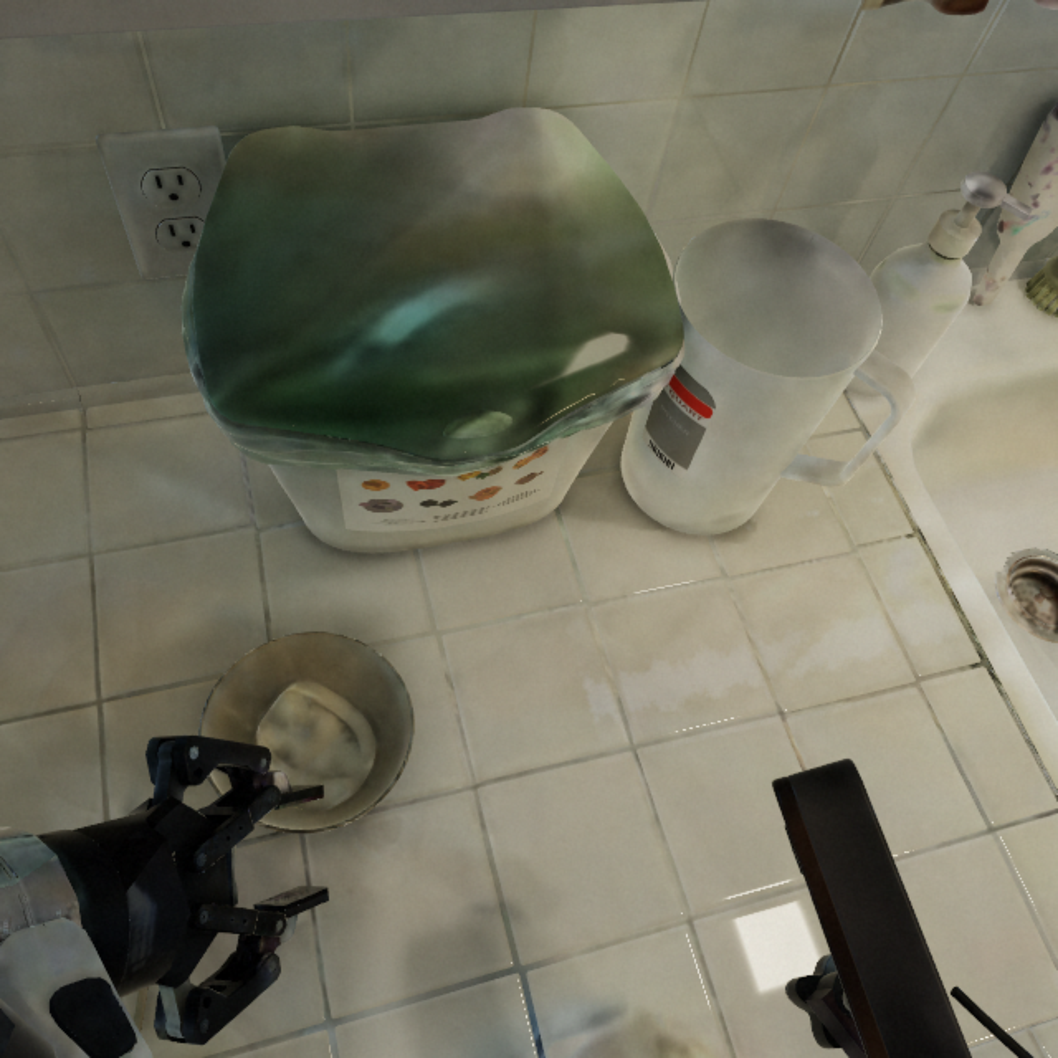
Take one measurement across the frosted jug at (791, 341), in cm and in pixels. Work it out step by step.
Physical size ≈ 21.6 cm
Edge pixels: (740, 525), (821, 236)
Size in the image = √((821 − 740)² + (525 − 236)²) = 300 px
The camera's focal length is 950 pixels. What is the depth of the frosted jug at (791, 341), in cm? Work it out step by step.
Depth = focal length × physical size / size in the image = 950 × 21.6 / 300 = 68.4 cm
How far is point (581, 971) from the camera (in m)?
0.57
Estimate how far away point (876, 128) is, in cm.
71.1
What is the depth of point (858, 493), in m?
0.77
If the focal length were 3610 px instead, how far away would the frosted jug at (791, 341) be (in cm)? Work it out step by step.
Depth = focal length × physical size / size in the image = 3610 × 21.6 / 300 = 259.9 cm
